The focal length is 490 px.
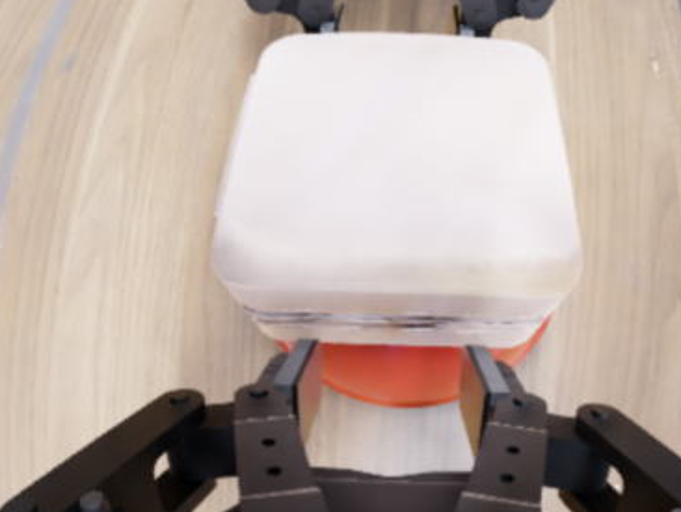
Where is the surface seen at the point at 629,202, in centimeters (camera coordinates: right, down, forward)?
(16.2, -3.5, 24.6)

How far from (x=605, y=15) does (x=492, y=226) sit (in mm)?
266

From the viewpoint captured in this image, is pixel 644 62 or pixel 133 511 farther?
pixel 644 62

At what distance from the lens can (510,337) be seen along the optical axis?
0.145 m

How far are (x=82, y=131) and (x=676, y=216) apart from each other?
0.372m

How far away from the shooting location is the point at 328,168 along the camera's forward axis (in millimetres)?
133

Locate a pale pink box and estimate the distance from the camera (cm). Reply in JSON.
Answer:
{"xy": [441, 134], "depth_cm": 13.5}

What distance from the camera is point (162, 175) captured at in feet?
0.905

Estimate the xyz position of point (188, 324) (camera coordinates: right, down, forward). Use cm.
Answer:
(-8.1, 3.5, 25.3)

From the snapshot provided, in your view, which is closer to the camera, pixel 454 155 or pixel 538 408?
pixel 538 408

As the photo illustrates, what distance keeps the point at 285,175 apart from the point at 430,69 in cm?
5.8

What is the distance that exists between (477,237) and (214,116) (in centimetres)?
21.0

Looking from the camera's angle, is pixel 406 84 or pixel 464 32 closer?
pixel 406 84

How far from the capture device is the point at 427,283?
0.118 metres

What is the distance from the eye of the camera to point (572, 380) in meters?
0.226

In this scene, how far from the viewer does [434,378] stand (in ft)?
0.674

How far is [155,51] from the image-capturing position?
30.1cm

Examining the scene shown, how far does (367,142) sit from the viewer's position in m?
0.136
